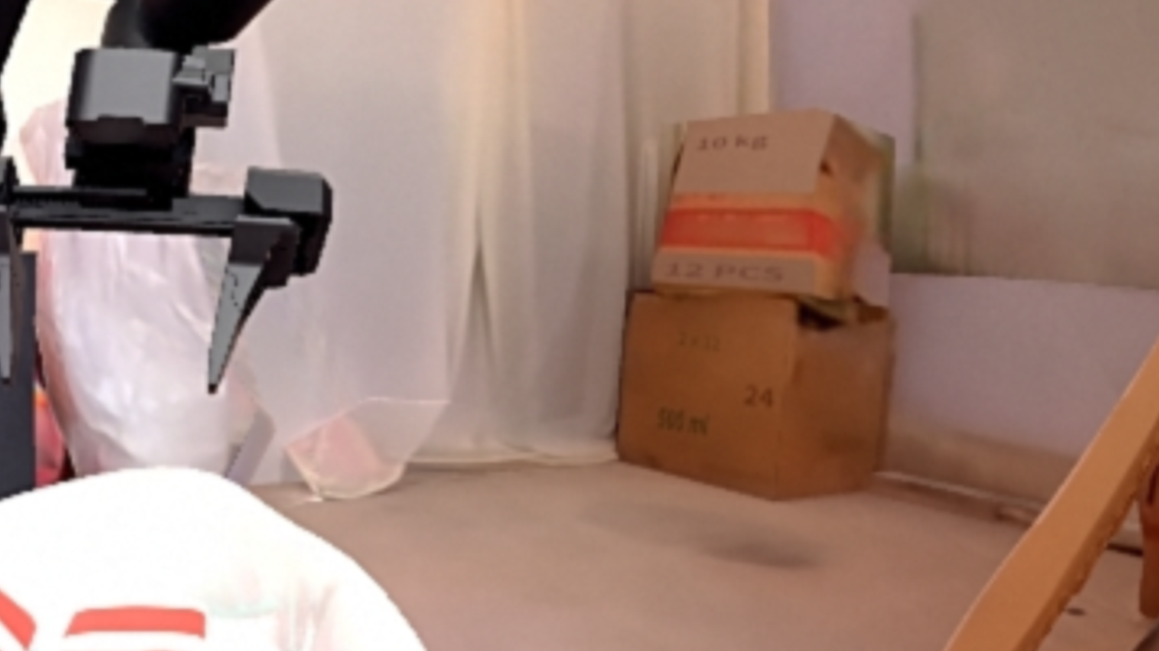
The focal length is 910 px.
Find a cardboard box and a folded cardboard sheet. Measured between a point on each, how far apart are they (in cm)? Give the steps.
Cardboard box: at (691, 362), depth ≈ 206.1 cm
Folded cardboard sheet: at (1095, 486), depth ≈ 69.7 cm
Gap in the image plane ≈ 26.5 cm
Depth gap = 206.1 - 69.7 = 136.4 cm
Total distance = √(gap in the image plane² + depth gap²) = √(26.5² + 136.4²) = 139.0 cm
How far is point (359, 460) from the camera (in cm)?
173.2
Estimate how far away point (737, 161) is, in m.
1.904
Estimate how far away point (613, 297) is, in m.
2.233
